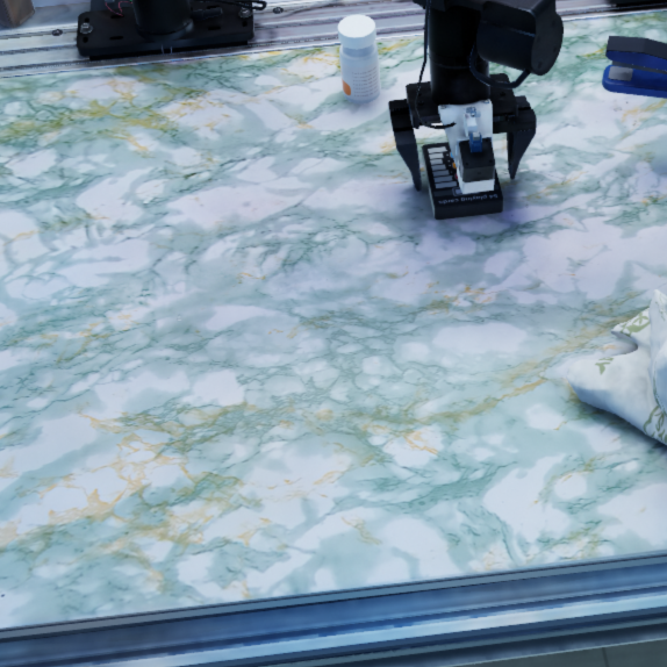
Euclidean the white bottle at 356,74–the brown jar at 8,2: 0.43 m.
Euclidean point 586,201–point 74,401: 0.54 m.
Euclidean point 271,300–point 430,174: 0.22 m.
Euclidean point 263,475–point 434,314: 0.23 m.
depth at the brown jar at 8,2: 1.53 m.
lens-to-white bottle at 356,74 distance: 1.40 m.
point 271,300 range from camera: 1.25 m.
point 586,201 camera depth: 1.30 m.
